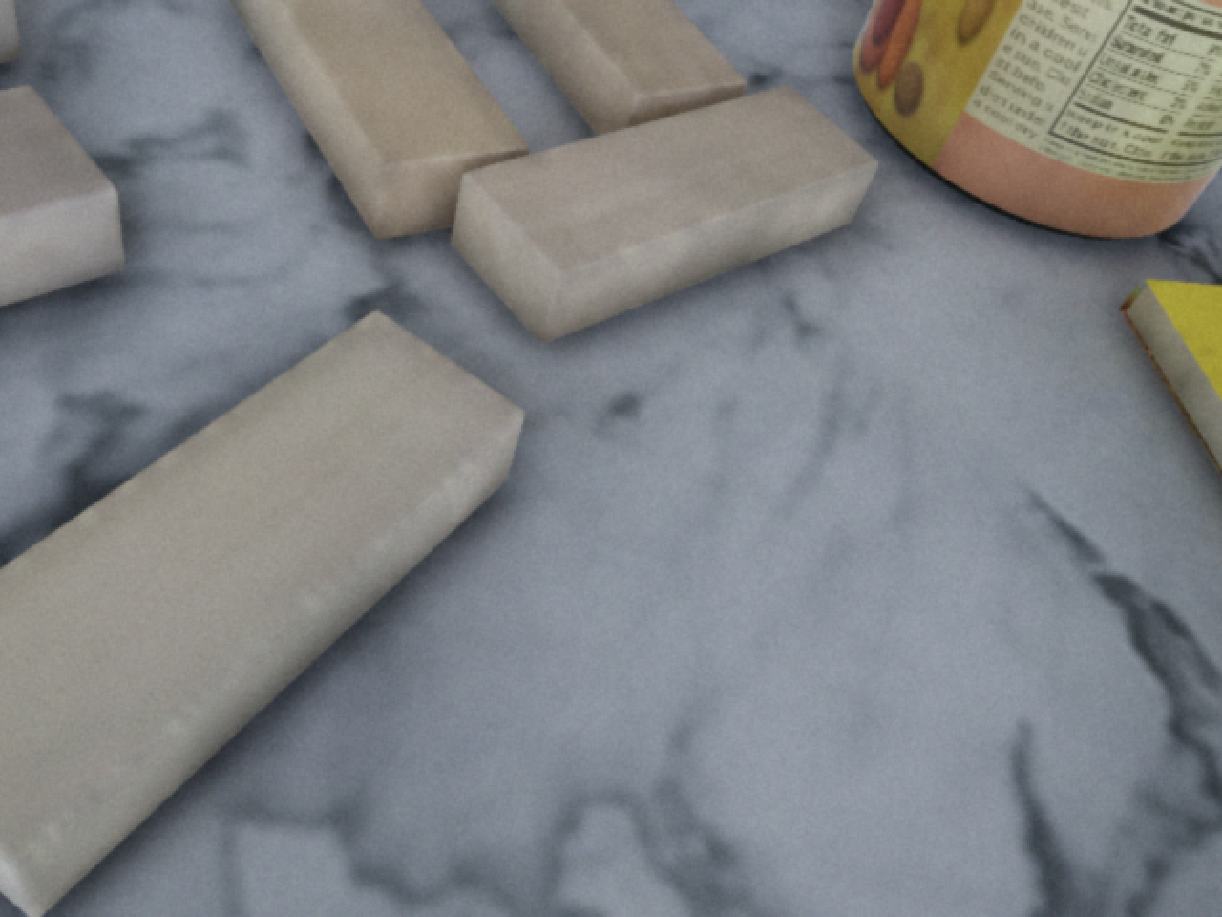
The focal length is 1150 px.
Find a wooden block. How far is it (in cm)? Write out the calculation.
Location: (140, 595)
Edges: (109, 495), (287, 685)
Size in pixels = sqrt((287 - 109)^2 + (685 - 495)^2) = 260 px
Real size: about 2.8 cm
Distance from the camera = focal length * real size / size in pixels = 1150 * 2.8 / 260 = 12.4 cm
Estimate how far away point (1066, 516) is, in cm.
18.7
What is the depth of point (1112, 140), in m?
0.22
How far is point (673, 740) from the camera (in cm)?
14.2
